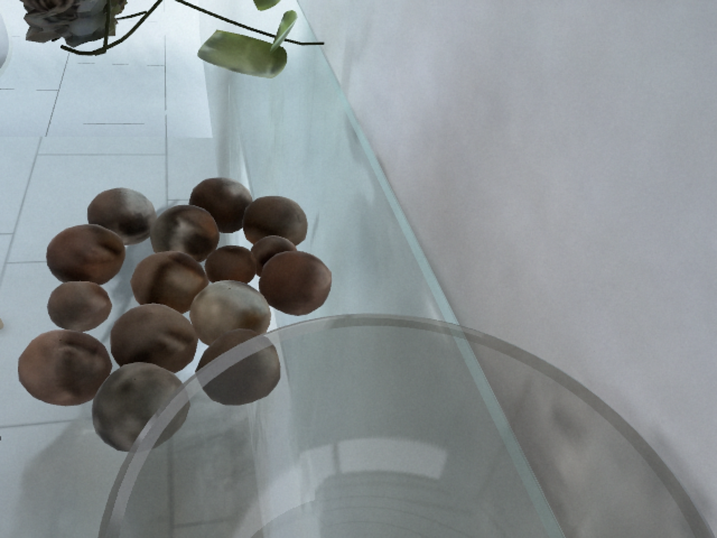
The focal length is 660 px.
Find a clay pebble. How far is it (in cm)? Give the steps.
Pixel: (171, 332)
Edge pixels: (111, 332), (198, 341)
Span in the image = √((198 - 111)² + (341 - 332)²) = 87 px
Actual span ≈ 2.3 cm
Distance from the camera = focal length × actual span / span in the image = 660 × 2.3 / 87 = 17.4 cm
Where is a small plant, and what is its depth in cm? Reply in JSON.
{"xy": [93, 26], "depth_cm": 34.8}
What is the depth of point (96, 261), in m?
0.202
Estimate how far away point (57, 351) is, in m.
0.166
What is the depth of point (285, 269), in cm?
20.5
